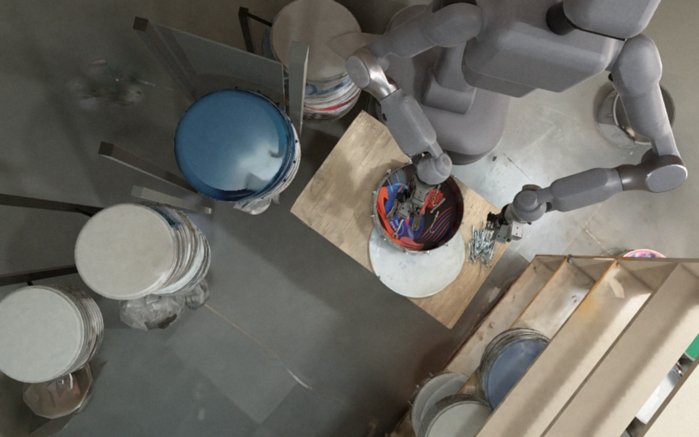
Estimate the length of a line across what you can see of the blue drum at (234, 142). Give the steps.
Physical span ≈ 36.7 cm
Edges: (222, 89), (248, 201)
Span in pixels = √((248 − 222)² + (201 − 89)²) = 115 px
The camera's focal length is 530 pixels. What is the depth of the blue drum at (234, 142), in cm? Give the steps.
Depth = focal length × physical span / span in pixels = 530 × 36.7 / 115 = 169.1 cm
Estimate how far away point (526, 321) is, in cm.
203.7
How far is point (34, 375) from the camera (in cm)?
165.9
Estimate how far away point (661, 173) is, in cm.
138.6
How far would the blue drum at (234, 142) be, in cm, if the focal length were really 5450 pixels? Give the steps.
Depth = focal length × physical span / span in pixels = 5450 × 36.7 / 115 = 1739.3 cm
